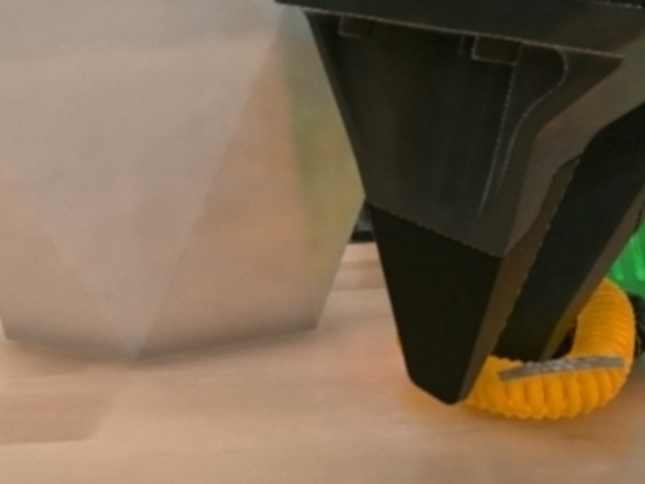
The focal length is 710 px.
The z-distance from the camera to the yellow spring keychain at x=523, y=384 is 5.7in.
The 3D distance between point x=210, y=41 and the yellow spring keychain at x=523, y=384 comes to 3.9in.
The distance from point x=589, y=260 to point x=157, y=41 is 4.0in.
